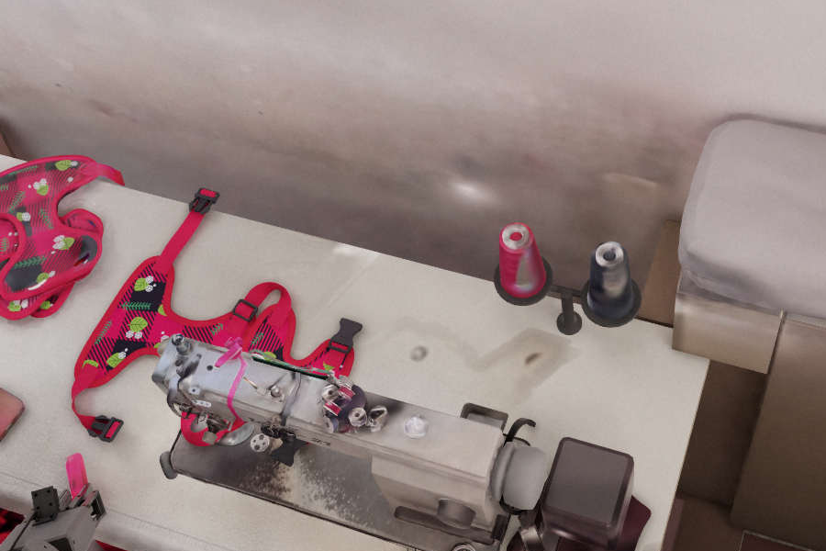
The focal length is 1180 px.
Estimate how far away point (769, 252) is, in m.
1.348
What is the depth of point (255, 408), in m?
1.422
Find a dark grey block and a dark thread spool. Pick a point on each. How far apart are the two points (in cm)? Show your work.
Dark grey block: pixel (598, 486), depth ≈ 141.9 cm
Dark thread spool: pixel (604, 291), depth ≈ 148.4 cm
Gap across the image ≈ 23.0 cm
Depth gap = 148.4 - 141.9 = 6.5 cm
Total distance = √(gap across the image² + depth gap²) = √(23.0² + 6.5²) = 23.9 cm
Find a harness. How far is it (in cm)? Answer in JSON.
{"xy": [53, 258], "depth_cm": 179.0}
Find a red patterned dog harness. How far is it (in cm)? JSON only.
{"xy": [114, 336], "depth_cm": 172.8}
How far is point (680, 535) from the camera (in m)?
2.240
